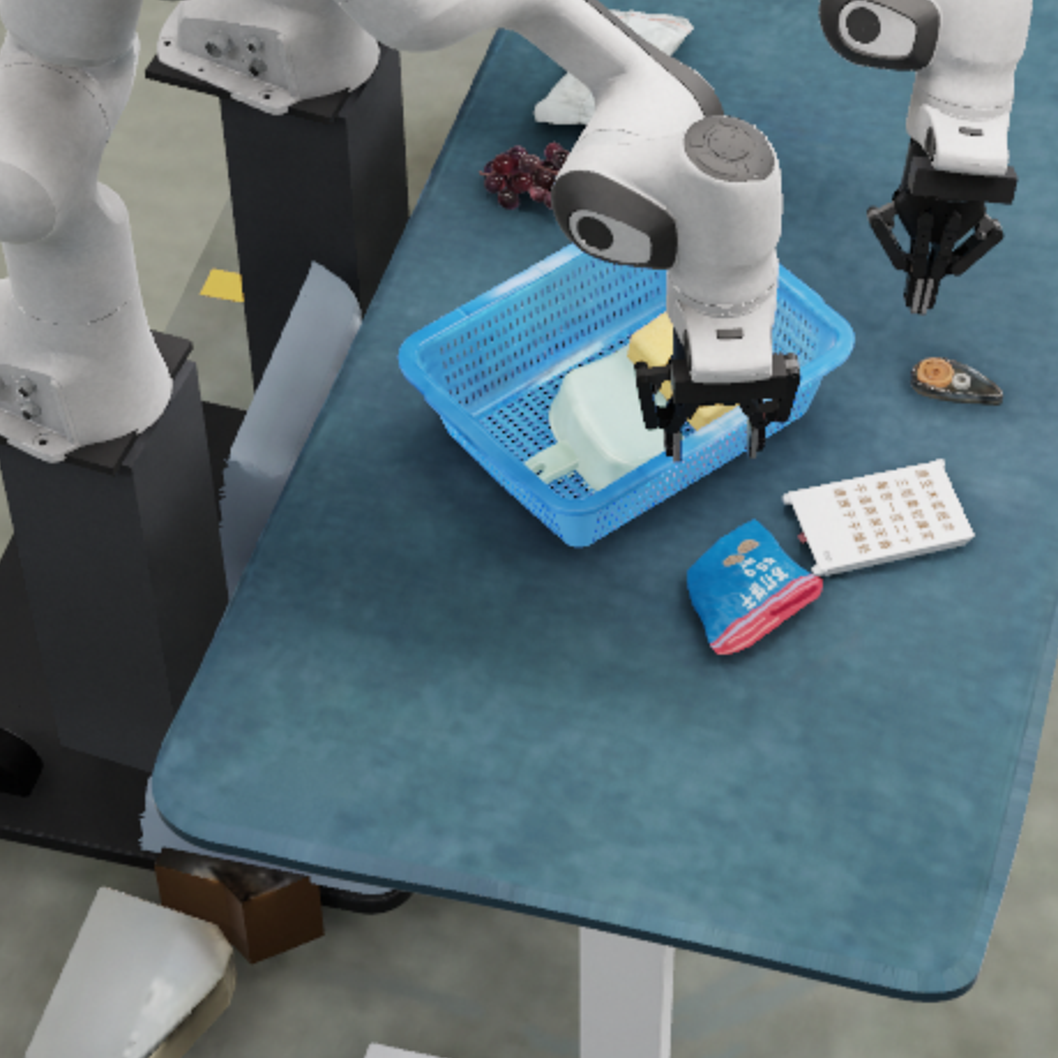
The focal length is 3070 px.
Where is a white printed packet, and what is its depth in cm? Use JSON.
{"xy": [870, 517], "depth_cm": 272.8}
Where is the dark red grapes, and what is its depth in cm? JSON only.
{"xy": [522, 169], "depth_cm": 297.9}
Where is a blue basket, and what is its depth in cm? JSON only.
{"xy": [637, 492], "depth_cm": 267.9}
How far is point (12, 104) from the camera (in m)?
2.490
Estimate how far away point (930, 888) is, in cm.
249.8
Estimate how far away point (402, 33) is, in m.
2.297
